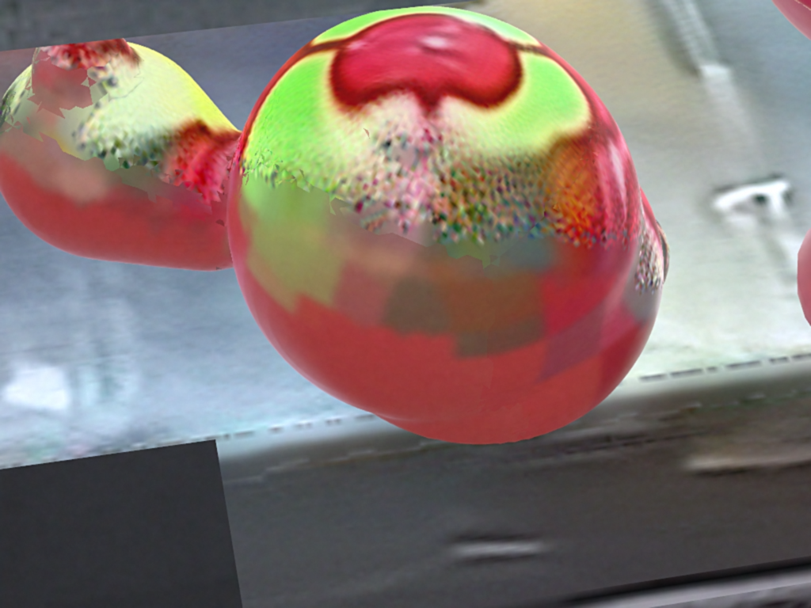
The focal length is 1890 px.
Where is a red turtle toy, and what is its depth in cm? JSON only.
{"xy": [402, 146], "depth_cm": 32.5}
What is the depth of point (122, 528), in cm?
15.4
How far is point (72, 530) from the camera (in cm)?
15.3
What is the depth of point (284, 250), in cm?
33.4
